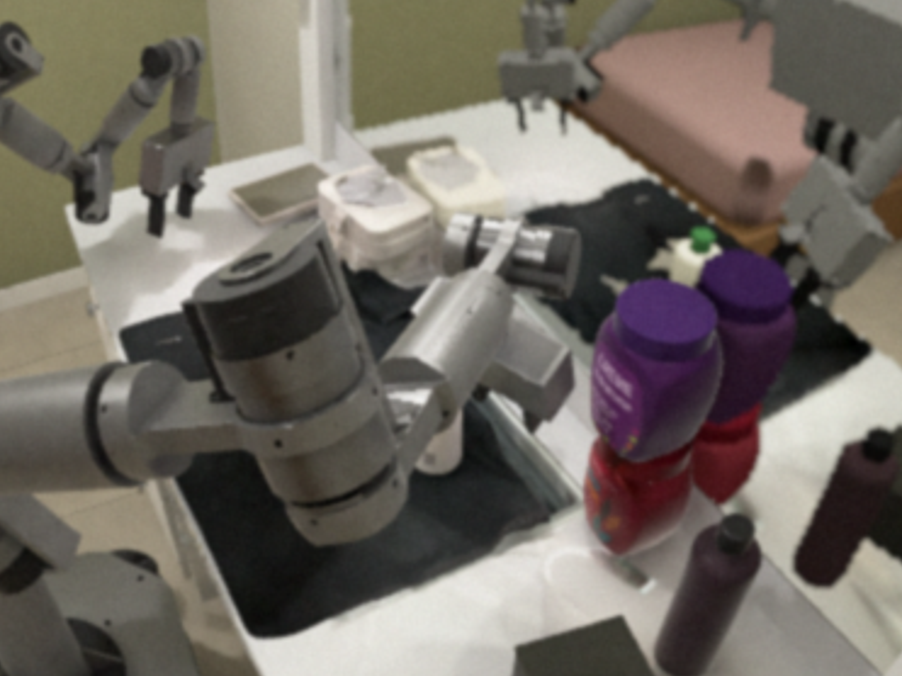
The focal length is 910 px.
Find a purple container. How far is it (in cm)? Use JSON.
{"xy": [664, 417], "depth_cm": 87.5}
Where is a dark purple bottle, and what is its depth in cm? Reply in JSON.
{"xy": [686, 623], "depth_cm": 83.0}
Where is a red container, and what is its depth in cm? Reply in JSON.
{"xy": [643, 507], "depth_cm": 94.6}
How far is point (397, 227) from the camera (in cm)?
137.0
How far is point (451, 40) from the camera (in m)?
1.235
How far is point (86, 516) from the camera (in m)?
1.951
